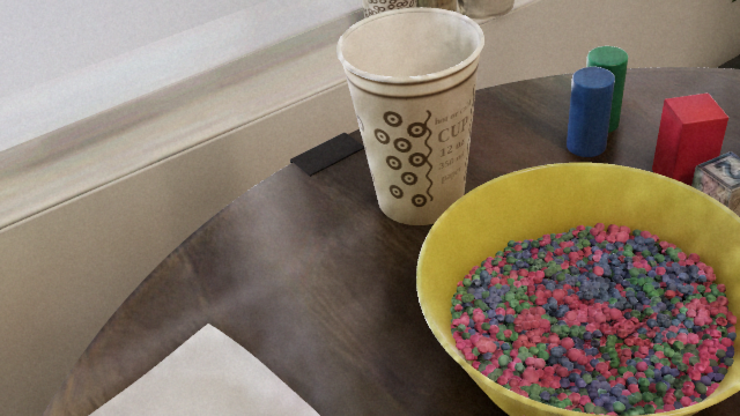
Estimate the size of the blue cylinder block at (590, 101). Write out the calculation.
True size ≈ 6.5 cm
Endpoints: (583, 157), (595, 67)
Size in pixels = √((595 − 583)² + (157 − 67)²) = 91 px
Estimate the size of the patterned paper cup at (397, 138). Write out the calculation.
True size ≈ 13.9 cm
Endpoints: (387, 217), (415, 8)
Size in pixels = √((415 − 387)² + (217 − 8)²) = 211 px
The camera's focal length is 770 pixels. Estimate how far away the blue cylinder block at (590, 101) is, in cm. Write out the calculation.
Distance = focal length × true size ÷ size in pixels = 770 × 6.5 ÷ 91 = 55.0 cm
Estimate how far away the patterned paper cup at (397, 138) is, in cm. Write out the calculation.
Distance = focal length × true size ÷ size in pixels = 770 × 13.9 ÷ 211 = 50.7 cm
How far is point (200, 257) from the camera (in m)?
0.52
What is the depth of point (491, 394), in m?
0.36
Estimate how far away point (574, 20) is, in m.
1.22
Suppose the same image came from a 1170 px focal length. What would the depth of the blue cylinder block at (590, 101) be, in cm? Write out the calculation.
Distance = focal length × true size ÷ size in pixels = 1170 × 6.5 ÷ 91 = 83.6 cm
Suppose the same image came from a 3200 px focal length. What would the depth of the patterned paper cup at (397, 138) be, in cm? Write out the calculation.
Distance = focal length × true size ÷ size in pixels = 3200 × 13.9 ÷ 211 = 210.8 cm
